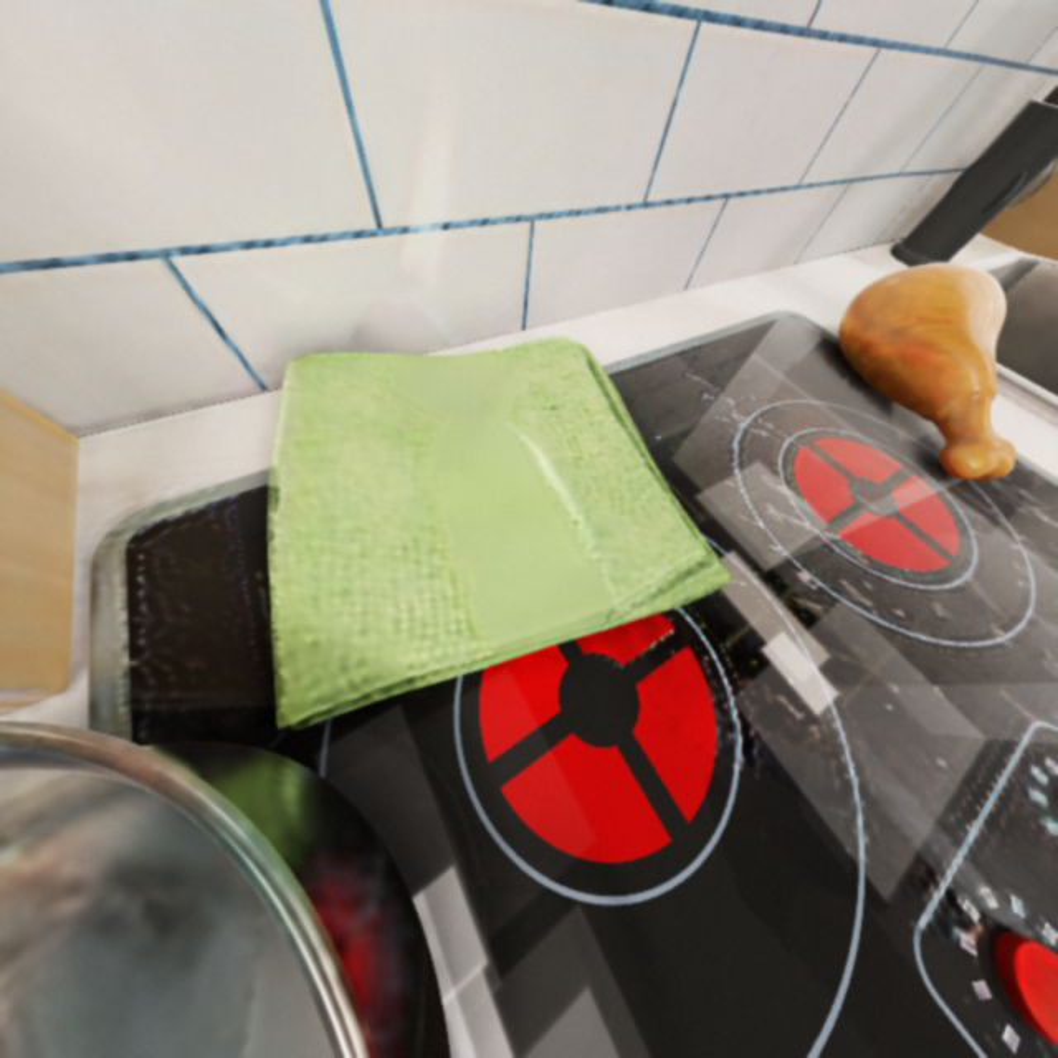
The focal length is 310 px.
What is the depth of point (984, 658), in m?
0.08
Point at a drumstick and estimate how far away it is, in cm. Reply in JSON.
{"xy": [929, 356], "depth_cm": 10.7}
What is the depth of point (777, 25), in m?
0.09
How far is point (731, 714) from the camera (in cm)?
6.6
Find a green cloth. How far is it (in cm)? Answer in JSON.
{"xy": [574, 514], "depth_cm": 7.7}
